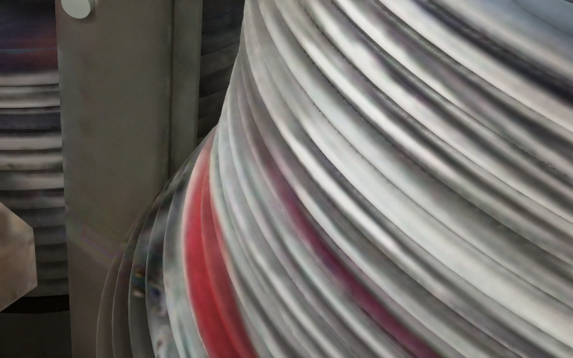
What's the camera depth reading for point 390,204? 31.5 centimeters
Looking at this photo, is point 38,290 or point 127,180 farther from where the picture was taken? Point 38,290
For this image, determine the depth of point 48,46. 55.3 centimeters
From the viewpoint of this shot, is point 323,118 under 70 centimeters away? Yes
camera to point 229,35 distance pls 58.7 centimeters
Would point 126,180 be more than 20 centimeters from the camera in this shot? Yes
